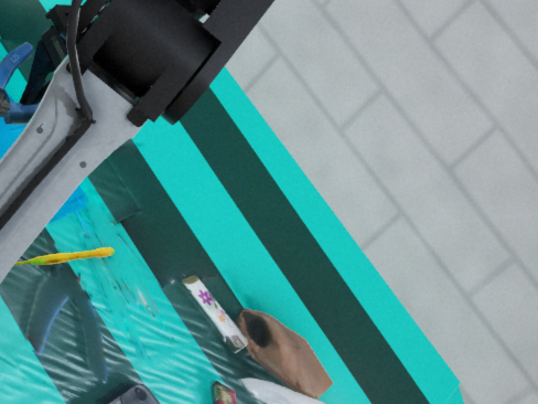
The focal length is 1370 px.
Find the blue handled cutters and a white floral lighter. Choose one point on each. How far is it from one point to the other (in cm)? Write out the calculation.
Blue handled cutters: at (3, 71), depth: about 121.8 cm
White floral lighter: at (236, 339), depth: about 128.8 cm
Gap across the image: about 32.3 cm
Depth gap = 128.8 - 121.8 = 7.0 cm
Distance = sqrt(gap across the image^2 + depth gap^2) = sqrt(32.3^2 + 7.0^2) = 33.0 cm
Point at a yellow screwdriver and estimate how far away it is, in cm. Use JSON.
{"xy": [67, 257], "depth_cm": 121.6}
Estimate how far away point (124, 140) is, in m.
0.844
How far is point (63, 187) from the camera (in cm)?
84.2
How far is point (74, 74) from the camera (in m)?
0.807
